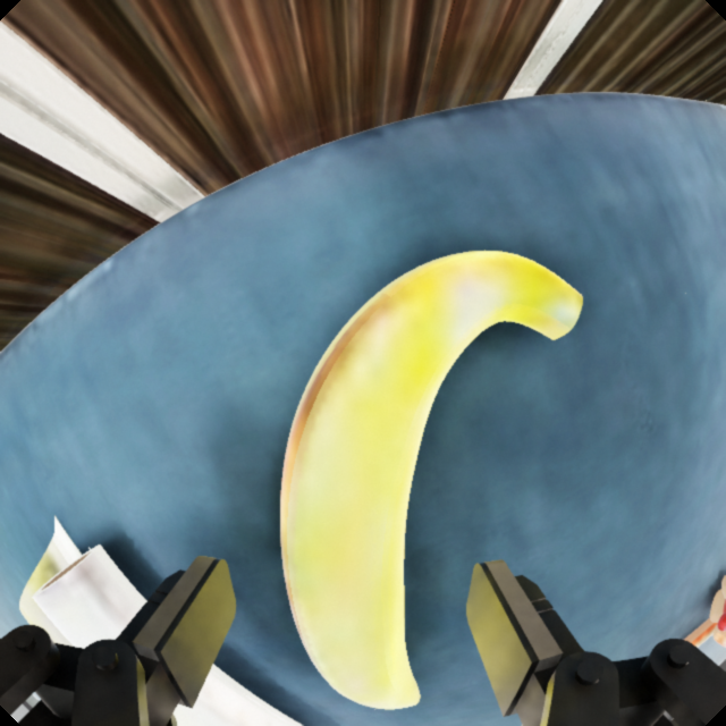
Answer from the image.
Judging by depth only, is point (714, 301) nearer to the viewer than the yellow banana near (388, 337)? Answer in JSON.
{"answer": false}
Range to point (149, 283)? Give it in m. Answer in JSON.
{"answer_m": 0.097}
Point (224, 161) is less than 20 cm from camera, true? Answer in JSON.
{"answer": false}
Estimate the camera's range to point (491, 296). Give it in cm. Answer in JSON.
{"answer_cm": 7.3}
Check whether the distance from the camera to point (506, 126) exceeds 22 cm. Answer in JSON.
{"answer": false}
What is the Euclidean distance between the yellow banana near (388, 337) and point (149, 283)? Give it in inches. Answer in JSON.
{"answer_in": 3.3}
